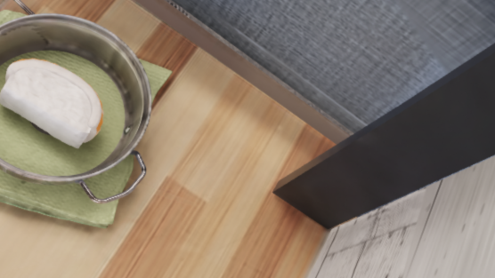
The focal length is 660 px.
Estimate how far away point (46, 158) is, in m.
0.364
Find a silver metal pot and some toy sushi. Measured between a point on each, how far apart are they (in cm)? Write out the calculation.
Silver metal pot: at (112, 51), depth ≈ 38.7 cm
Toy sushi: at (75, 111), depth ≈ 35.3 cm
Difference across the image ≈ 3.6 cm
Depth difference = 38.7 - 35.3 = 3.4 cm
Total distance = √(difference across the image² + depth difference²) = √(3.6² + 3.4²) = 5.0 cm
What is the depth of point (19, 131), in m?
0.363
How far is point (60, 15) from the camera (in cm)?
36.9
